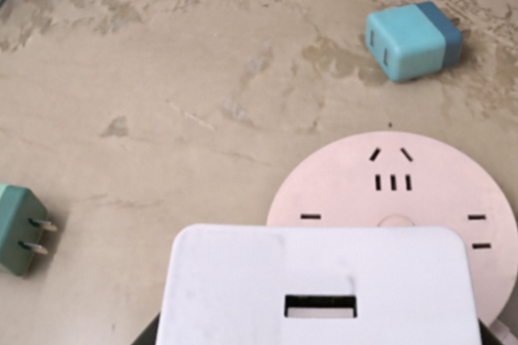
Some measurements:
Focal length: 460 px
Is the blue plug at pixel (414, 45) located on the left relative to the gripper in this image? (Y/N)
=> N
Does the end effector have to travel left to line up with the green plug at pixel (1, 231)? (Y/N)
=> Y
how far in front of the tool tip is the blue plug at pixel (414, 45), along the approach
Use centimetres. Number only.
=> 17
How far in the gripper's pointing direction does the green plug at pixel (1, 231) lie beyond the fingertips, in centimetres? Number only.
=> 7
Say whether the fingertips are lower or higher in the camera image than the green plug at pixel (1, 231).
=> lower
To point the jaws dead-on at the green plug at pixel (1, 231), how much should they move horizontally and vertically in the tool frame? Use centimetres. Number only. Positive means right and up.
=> -14, -4
